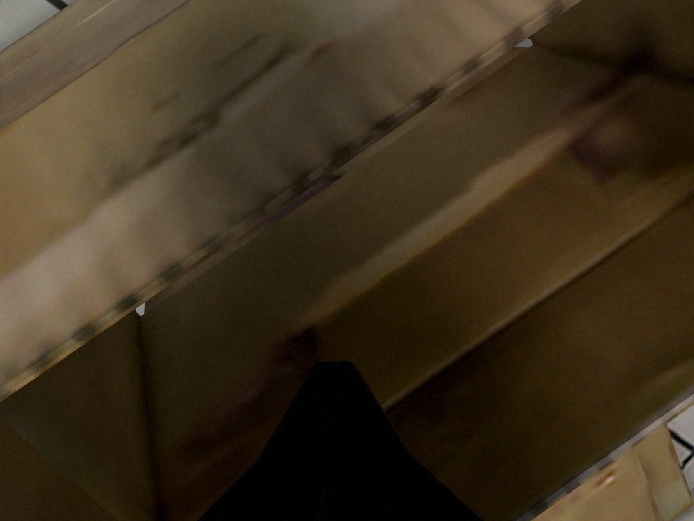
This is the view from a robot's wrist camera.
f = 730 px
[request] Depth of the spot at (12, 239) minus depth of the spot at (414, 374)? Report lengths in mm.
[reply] -67 millimeters
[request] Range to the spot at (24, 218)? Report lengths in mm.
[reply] 120 millimeters
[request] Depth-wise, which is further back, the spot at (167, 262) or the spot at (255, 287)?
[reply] the spot at (255, 287)
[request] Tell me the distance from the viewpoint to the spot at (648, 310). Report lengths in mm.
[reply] 162 millimeters
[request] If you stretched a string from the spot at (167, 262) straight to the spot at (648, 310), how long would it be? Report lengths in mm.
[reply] 109 millimeters
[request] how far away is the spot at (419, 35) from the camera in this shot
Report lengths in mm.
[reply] 113 millimeters
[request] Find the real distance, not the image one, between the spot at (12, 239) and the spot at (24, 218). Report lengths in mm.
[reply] 4 millimeters
